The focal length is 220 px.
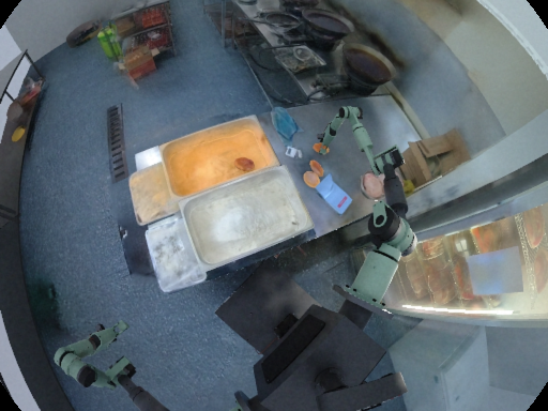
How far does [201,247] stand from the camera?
3.200ft

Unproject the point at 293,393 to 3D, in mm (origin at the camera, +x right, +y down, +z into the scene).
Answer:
(42, 400, 360)

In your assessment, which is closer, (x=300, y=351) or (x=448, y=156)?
(x=300, y=351)

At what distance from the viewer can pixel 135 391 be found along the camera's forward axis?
43.8 cm

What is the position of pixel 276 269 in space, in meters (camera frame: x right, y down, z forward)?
(0.018, 0.430, 1.476)

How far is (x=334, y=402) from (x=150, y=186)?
1.18 m

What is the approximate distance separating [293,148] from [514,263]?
1266 mm

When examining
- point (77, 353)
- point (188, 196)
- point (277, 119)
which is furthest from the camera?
point (277, 119)

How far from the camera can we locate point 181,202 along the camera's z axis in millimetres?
930

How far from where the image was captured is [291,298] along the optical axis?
1431 millimetres

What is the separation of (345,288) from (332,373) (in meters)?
0.23

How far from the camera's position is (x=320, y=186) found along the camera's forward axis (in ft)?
3.79

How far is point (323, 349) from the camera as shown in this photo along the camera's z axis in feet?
1.31

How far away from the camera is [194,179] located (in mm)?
1090

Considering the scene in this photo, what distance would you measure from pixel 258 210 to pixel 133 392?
938 millimetres

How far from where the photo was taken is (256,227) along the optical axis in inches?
41.43

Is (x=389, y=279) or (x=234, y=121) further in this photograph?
(x=234, y=121)
